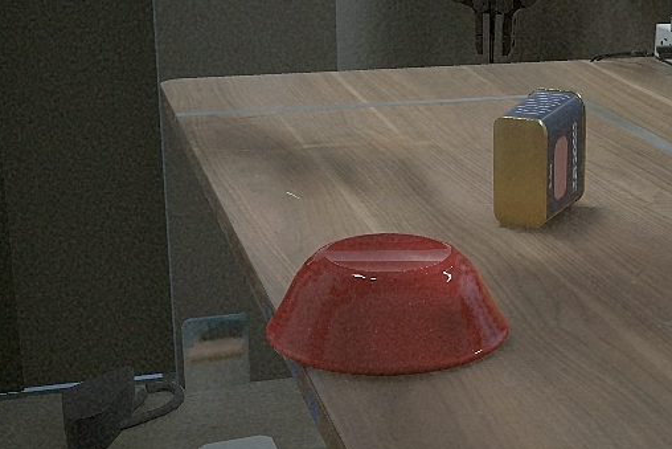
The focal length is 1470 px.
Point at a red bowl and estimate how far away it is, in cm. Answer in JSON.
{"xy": [406, 289], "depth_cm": 91.9}
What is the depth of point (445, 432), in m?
0.831
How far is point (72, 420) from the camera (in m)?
2.785
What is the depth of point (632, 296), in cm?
105.6
